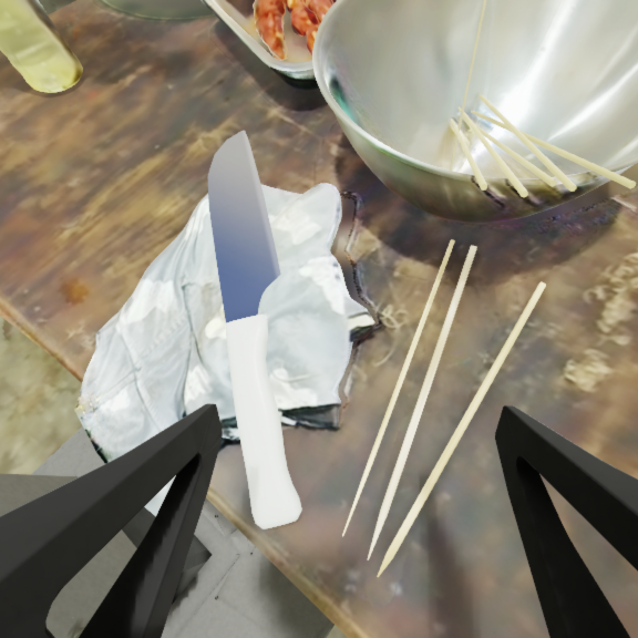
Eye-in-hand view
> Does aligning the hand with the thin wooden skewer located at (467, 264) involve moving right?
Yes.
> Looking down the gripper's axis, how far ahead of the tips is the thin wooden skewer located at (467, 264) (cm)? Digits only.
17.1
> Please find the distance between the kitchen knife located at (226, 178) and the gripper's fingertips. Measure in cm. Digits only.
21.0
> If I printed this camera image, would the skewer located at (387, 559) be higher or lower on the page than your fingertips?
Lower.
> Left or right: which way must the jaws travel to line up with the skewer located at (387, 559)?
right
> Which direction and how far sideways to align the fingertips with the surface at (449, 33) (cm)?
right 7.9
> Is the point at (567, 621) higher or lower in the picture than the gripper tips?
Lower.
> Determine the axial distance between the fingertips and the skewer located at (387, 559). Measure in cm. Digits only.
2.1
